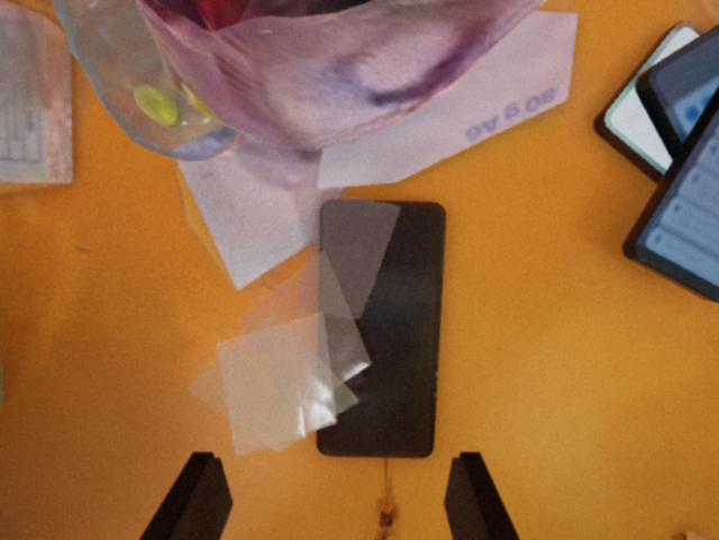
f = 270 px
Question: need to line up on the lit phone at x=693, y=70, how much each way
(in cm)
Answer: right: 19.8 cm / up: 15.6 cm

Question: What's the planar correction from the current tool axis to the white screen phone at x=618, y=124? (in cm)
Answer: right: 16.5 cm / up: 12.9 cm

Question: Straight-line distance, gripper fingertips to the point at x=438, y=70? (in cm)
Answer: 16.2 cm

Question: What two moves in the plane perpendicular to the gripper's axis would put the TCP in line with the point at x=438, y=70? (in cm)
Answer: right: 4.0 cm / up: 14.1 cm

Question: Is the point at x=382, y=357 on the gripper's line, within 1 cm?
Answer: no

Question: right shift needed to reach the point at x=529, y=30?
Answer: yes

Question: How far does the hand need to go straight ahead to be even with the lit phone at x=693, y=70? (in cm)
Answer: 12.1 cm

